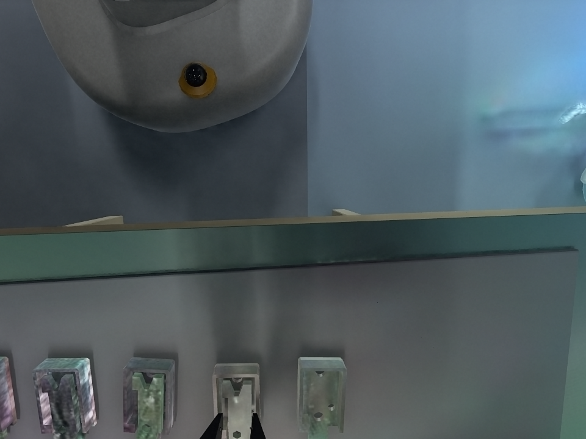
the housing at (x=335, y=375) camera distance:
11.2 cm
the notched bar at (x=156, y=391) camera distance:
9.9 cm
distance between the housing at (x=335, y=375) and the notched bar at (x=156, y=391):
7.3 cm
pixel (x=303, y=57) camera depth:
75.7 cm
